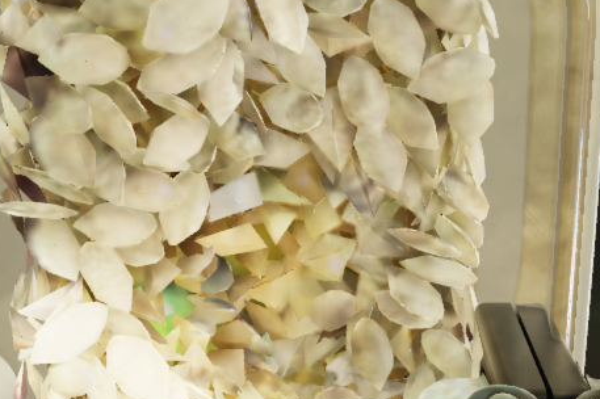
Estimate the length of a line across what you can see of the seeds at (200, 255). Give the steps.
Actual size ≈ 9.7 cm
Endpoints: (26, 265), (483, 239)
Size in pixels = √((483 - 26)² + (265 - 239)²) = 458 px
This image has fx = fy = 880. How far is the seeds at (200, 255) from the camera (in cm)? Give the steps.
Distance = focal length × actual size / size in pixels = 880 × 9.7 / 458 = 18.6 cm
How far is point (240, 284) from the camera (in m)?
0.218
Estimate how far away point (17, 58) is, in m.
0.175
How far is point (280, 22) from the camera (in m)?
0.170
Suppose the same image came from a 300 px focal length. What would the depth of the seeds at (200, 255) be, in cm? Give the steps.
Distance = focal length × actual size / size in pixels = 300 × 9.7 / 458 = 6.4 cm
